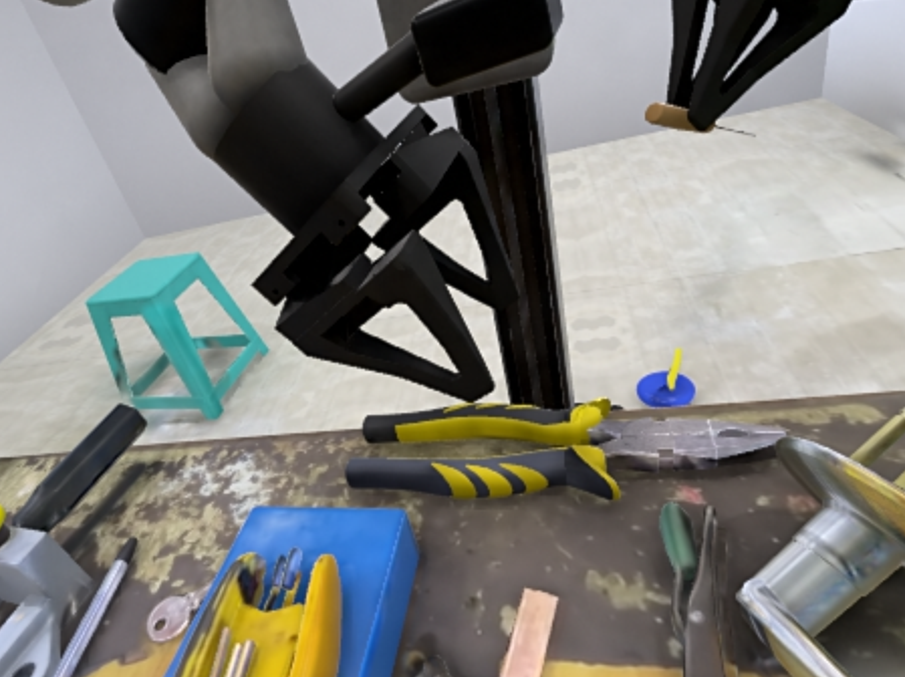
Any idea how far the chrome door handle seen at 783,593 is from the turquoise plastic stool seen at 134,285, in centimeters? No need to be exact. Tell me briefly.
Answer:
That's roughly 190 centimetres.
The turquoise plastic stool: how wide, in centimeters? No need to be exact. Tell me briefly.
Answer:
About 48 centimetres, judging by the image.
From the camera, how far is the turquoise plastic stool, in centimeters? No need to be exact. Tell me briefly.
Answer:
I'd say 185 centimetres.
